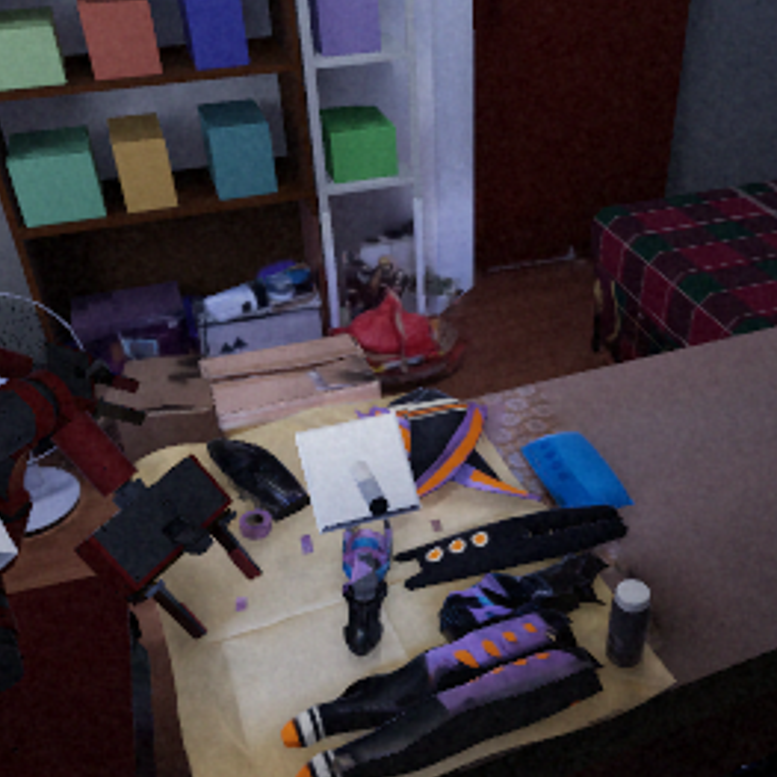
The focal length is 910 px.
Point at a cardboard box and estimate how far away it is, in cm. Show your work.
Pixel: (347, 379)
Opposite edges: (213, 399), (365, 360)
Apparent span = √((365 − 213)² + (399 − 360)²) = 157 px
True span ≈ 26.9 cm
Distance from the camera = focal length × true span / apparent span = 910 × 26.9 / 157 = 155.9 cm
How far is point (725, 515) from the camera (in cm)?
131.5
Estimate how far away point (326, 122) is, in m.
2.65
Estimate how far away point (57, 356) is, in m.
1.47
